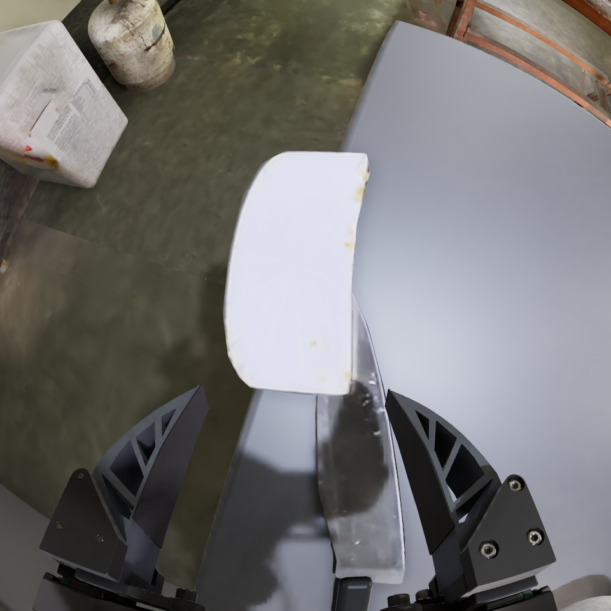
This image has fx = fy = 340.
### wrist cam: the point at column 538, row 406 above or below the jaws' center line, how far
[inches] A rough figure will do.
down 2 in

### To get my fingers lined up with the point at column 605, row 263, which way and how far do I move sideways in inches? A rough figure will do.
right 9 in

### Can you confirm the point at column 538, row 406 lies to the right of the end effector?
yep

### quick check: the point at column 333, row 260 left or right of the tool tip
right

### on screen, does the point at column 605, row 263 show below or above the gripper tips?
above

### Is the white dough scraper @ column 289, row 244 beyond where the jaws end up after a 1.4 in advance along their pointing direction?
yep

